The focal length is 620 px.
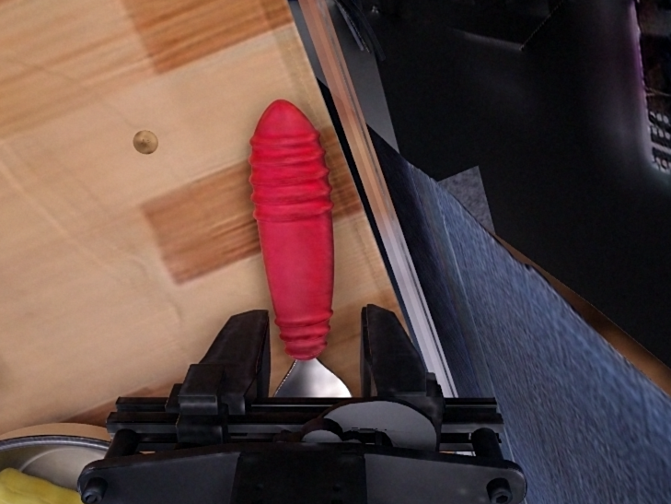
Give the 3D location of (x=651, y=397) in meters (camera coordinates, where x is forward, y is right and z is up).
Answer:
(0.101, 0.051, -0.024)

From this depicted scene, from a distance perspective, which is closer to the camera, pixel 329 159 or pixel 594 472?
pixel 594 472

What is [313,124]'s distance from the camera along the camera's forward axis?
0.608ft

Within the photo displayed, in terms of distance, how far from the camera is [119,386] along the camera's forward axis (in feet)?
0.685

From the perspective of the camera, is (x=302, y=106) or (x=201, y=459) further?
(x=302, y=106)

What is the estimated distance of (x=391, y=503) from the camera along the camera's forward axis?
14.2 centimetres

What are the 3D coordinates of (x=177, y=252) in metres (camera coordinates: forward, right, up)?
(0.193, -0.050, 0.000)

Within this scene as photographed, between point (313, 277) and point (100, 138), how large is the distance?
2.89 inches

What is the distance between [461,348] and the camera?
265 mm

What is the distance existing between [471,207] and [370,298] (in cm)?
70.4

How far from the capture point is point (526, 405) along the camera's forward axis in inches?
7.48

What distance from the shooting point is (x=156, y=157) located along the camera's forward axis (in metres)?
0.180

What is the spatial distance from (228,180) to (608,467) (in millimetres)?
126

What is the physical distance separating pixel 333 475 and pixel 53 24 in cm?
13.3

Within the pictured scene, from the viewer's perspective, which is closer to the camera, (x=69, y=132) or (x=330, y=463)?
(x=330, y=463)

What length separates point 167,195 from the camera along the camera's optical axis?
0.608 ft

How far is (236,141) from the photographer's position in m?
0.183
